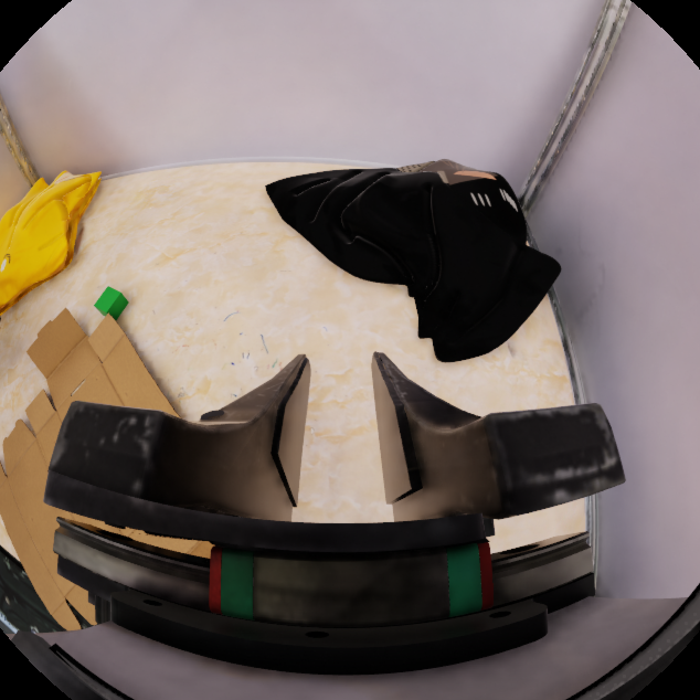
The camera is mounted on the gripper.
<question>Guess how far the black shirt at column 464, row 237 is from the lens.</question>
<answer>Around 0.329 meters.</answer>
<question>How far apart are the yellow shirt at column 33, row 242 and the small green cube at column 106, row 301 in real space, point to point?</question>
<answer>~0.265 meters</answer>
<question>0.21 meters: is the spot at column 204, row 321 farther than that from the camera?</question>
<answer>yes</answer>
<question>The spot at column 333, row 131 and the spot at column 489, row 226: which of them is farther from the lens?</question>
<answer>Looks like the spot at column 333, row 131.</answer>
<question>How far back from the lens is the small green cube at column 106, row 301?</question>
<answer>The depth is 0.293 meters.</answer>
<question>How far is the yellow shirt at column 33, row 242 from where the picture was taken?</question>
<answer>0.299 meters.</answer>
